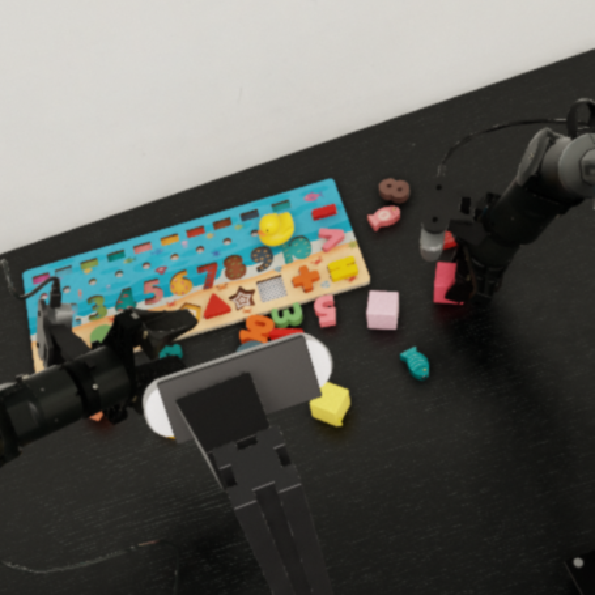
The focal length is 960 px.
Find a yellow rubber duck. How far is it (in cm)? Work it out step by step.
Pixel: (277, 230)
Edges: (257, 231), (294, 227)
Size in pixels = √((294 - 257)² + (231 - 227)²) = 37 px
Physical size ≈ 4.8 cm
Distance from the camera = focal length · physical size / size in pixels = 960 · 4.8 / 37 = 124.5 cm
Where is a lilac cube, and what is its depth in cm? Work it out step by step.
Pixel: (383, 311)
Edges: (381, 329), (383, 291)
Size in pixels = √((383 - 381)² + (329 - 291)²) = 38 px
Physical size ≈ 4.6 cm
Distance from the camera = focal length · physical size / size in pixels = 960 · 4.6 / 38 = 116.2 cm
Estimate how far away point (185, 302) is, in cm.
124.3
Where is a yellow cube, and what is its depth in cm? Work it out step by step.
Pixel: (339, 400)
Edges: (323, 421), (337, 385)
Size in pixels = √((337 - 323)² + (421 - 385)²) = 39 px
Physical size ≈ 4.6 cm
Distance from the camera = focal length · physical size / size in pixels = 960 · 4.6 / 39 = 113.2 cm
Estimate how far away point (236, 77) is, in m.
1.223
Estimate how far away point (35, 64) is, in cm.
113.7
